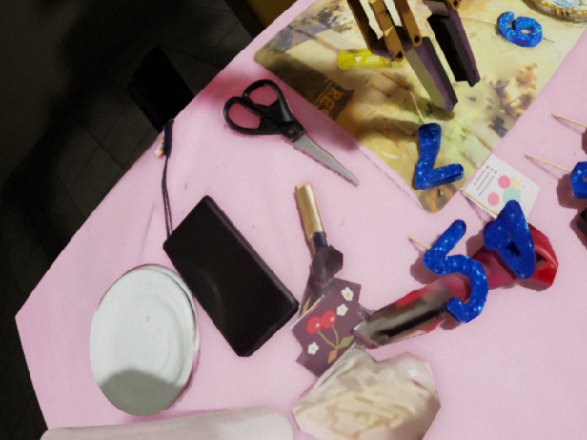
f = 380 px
Input: Along the viewing direction, how far away is the white plate at [131, 349]?
Output: 373 millimetres
Input: Estimate depth: the scissors at [284, 125].
Output: 403 millimetres
Input: Say how far the black rectangular slab at [205, 231] is from the white plate at [131, 349].
Output: 156 millimetres
Input: Guess how far the black rectangular slab at [205, 231] is from the lens.
Output: 392 millimetres
Input: Depth estimate for the spot at [279, 48], please.
Output: 459 millimetres
Input: how far between the spot at [291, 38] and the scissors at [284, 125]
Output: 145 millimetres
